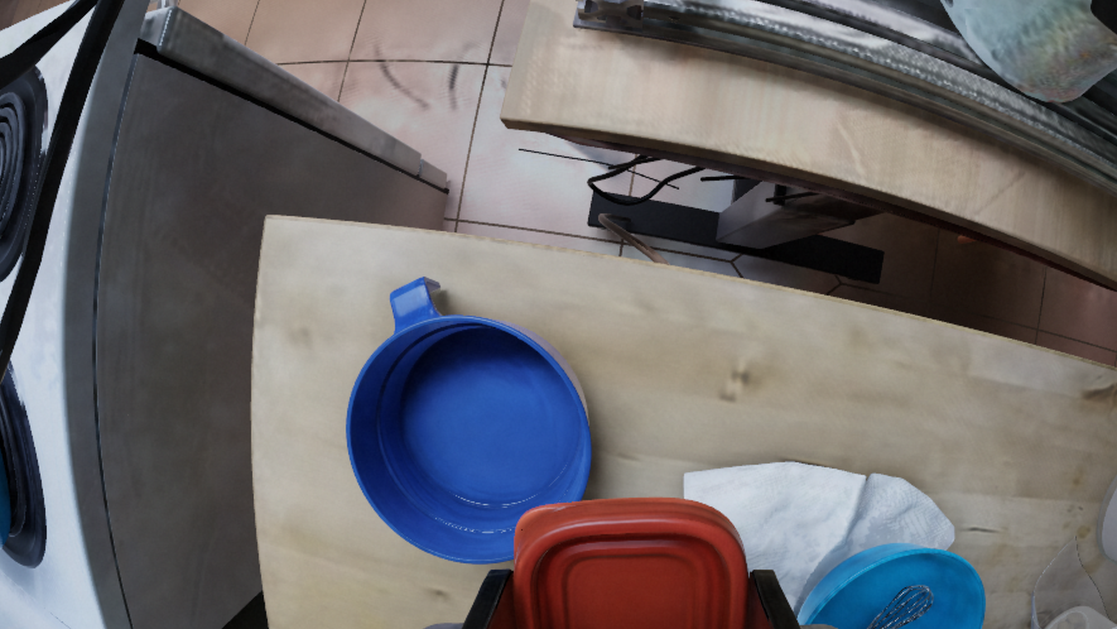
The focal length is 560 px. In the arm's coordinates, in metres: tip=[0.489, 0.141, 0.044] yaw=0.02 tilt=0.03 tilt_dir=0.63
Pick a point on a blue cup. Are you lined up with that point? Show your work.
Blue cup: pixel (501, 438)
Where the gripper would land: (629, 469)
Error right in the image ≈ -0.063 m
Error up in the image ≈ 0.016 m
Image right, in the arm's axes = (cos(yaw), sin(yaw)) = (cos(0.02), sin(0.02)) = (1.000, 0.020)
Image up, in the arm's axes = (-sin(yaw), cos(yaw)) = (-0.020, 1.000)
Move = error right * image right + error up * image up = -0.063 * (1.000, 0.020) + 0.016 * (-0.020, 1.000) = (-0.063, 0.015) m
New position = tip + move = (0.489, 0.141) + (-0.063, 0.015) = (0.426, 0.156) m
Length of the move = sqrt((-0.063)^2 + 0.015^2) = 0.065 m
Lined up (within 0.02 m)? 0.065 >= 0.02, so no
